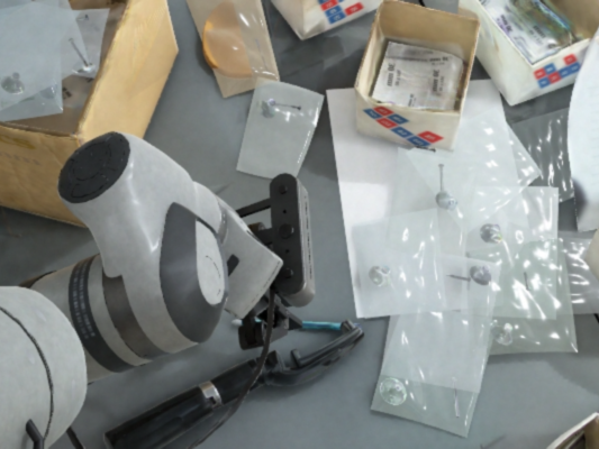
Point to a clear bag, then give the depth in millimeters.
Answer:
[282,128], 1305 millimeters

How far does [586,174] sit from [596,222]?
0.059 meters

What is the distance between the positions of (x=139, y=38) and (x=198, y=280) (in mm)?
451

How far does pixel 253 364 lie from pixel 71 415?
51.5 centimetres

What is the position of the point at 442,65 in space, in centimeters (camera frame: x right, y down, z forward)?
(17.6, -19.6, 134.0)

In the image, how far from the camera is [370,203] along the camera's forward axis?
1274 mm

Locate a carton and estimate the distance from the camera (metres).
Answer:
(408, 66), 1.342 metres

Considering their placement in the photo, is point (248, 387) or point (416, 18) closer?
point (248, 387)

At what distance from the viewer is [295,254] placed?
0.959 m

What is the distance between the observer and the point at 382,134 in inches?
51.26

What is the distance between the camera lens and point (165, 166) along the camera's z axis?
34.48 inches

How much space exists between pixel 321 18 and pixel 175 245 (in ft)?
1.950

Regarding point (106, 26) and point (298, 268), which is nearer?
point (298, 268)

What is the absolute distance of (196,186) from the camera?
0.927 meters

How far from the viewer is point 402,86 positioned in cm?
132.7

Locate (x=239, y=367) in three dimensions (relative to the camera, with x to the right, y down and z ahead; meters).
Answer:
(-0.063, 0.151, 1.145)

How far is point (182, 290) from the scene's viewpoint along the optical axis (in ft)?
2.698

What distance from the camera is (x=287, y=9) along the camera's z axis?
1.359m
